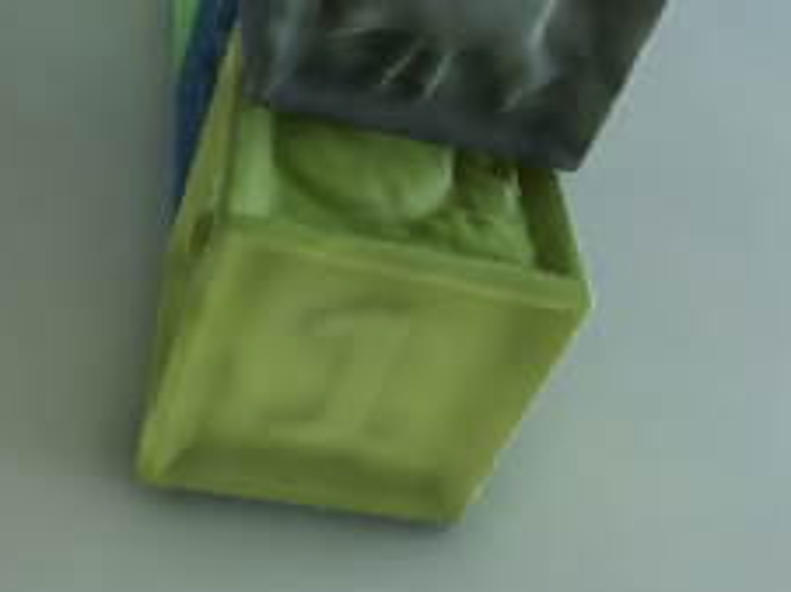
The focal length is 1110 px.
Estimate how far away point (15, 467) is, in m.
0.165
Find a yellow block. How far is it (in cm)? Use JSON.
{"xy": [418, 341], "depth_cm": 16.4}
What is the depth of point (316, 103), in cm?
16.2
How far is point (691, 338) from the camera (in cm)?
26.1
